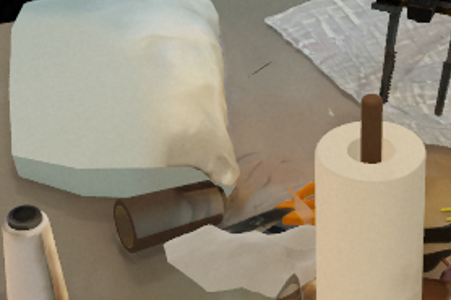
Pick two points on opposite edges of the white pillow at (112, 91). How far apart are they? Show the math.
Physical size ~ 24.8 cm
Edge pixels: (10, 93), (225, 89)
Size in pixels = sqrt((225 - 10)**2 + (93 - 89)**2) = 215 px
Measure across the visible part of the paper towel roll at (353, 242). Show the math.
Physical size ~ 9.2 cm
Edge pixels: (316, 242), (423, 242)
Size in pixels = 423 - 316 = 107 px
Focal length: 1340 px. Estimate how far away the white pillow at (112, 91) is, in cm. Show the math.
Distance from the camera = focal length * physical size / size in pixels = 1340 * 24.8 / 215 = 154.6 cm
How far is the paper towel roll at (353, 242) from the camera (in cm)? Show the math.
Distance from the camera = focal length * physical size / size in pixels = 1340 * 9.2 / 107 = 115.2 cm
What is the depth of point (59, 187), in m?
1.451
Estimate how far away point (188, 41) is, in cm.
153.1
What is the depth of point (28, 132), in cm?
146.8
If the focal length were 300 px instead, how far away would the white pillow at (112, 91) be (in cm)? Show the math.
Distance from the camera = focal length * physical size / size in pixels = 300 * 24.8 / 215 = 34.6 cm
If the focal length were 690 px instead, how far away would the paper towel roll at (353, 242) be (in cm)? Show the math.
Distance from the camera = focal length * physical size / size in pixels = 690 * 9.2 / 107 = 59.3 cm
